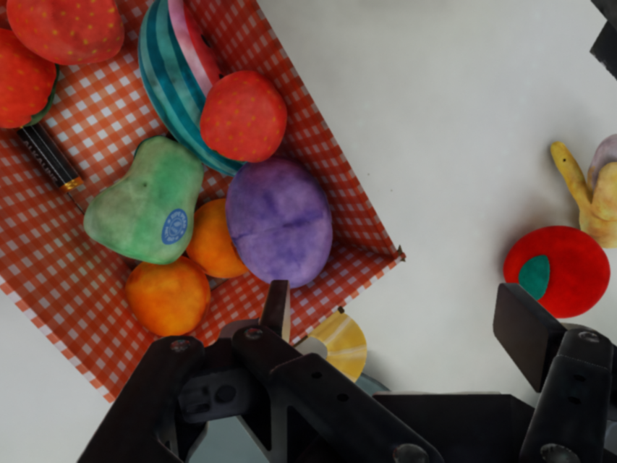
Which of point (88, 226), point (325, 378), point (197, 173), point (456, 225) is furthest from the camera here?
point (456, 225)

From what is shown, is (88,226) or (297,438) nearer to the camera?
(297,438)

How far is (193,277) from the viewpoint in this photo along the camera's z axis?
0.948ft

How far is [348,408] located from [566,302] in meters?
0.332

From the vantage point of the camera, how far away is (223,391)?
0.115 metres

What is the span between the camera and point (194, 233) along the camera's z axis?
29.2 cm

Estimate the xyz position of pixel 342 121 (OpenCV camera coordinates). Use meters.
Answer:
(0.027, -0.088, 0.345)

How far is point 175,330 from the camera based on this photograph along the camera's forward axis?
286mm

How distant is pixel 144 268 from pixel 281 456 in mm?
212

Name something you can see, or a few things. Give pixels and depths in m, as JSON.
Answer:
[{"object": "green plush toy", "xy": [161, 189], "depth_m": 0.265}, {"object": "purple plush toy", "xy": [259, 209], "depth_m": 0.252}, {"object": "battery", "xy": [34, 142], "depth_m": 0.272}, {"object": "plush orange", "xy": [152, 294], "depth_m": 0.276}, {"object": "large red plush toy", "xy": [555, 261], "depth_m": 0.348}]

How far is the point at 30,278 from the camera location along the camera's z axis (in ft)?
0.736

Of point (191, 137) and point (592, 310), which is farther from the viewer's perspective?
point (592, 310)

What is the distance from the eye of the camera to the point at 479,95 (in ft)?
1.227

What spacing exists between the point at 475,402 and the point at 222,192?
0.838 ft

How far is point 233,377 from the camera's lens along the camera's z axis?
0.114 metres

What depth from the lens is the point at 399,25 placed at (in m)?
0.344

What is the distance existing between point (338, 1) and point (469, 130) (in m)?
0.154

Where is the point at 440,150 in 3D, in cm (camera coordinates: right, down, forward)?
(11.5, -7.0, 37.3)
